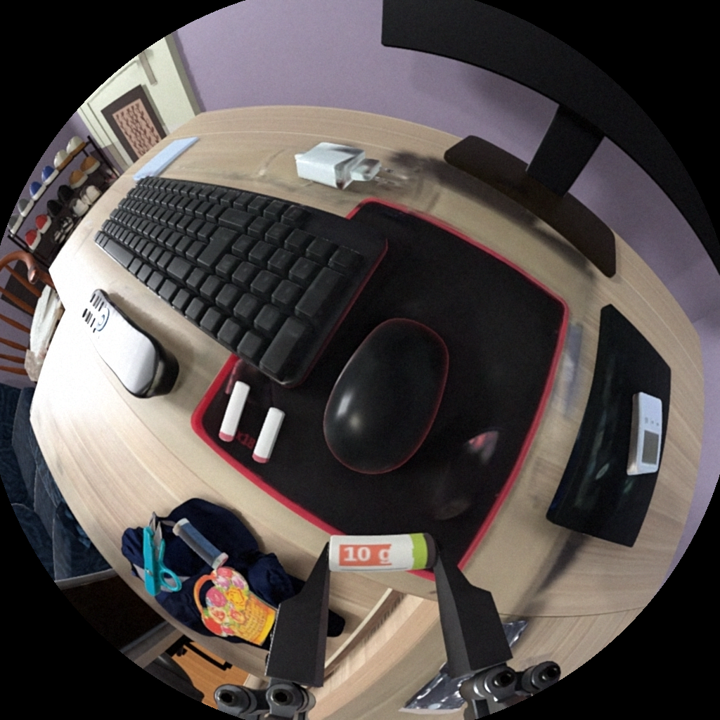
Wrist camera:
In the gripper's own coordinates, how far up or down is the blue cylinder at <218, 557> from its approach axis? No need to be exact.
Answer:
down by 0.12 m
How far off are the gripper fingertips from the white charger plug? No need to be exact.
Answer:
0.27 m
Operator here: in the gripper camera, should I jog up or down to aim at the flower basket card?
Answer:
down
